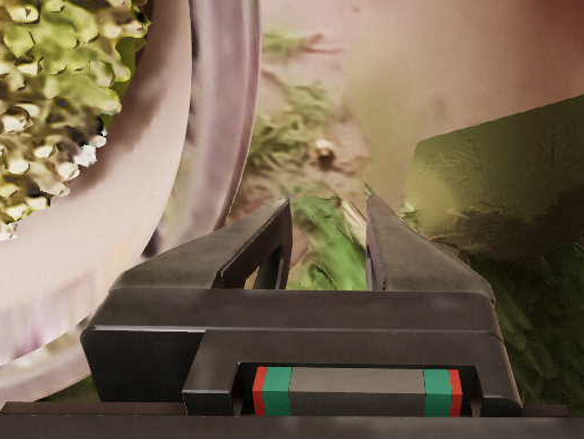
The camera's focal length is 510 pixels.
Q: I need to know: is pixel (270, 152) nearer the camera than pixel (185, 42) is? Write 1 for yes and 0 for no.
A: 0
Q: Pixel (64, 49) — depth? (Unit: centimeters)
A: 27.4
Q: please estimate depth for pixel (537, 38)
(Unit: centimeters)
A: 28.9
Q: What is the depth value of pixel (465, 431)? (Unit: centimeters)
A: 6.9
